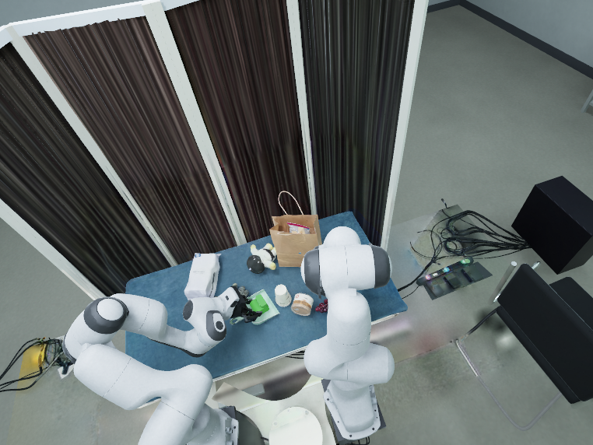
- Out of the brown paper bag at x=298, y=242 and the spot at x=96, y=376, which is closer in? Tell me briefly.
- It's the spot at x=96, y=376.
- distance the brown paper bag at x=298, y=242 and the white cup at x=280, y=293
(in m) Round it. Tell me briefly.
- Estimated: 0.2 m.
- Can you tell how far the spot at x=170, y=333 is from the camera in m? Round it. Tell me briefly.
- Somewhere near 1.2 m.
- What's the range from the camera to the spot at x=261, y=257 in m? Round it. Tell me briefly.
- The spot at x=261, y=257 sits about 1.6 m away.
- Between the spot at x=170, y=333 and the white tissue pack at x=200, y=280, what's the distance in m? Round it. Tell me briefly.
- Around 0.3 m.
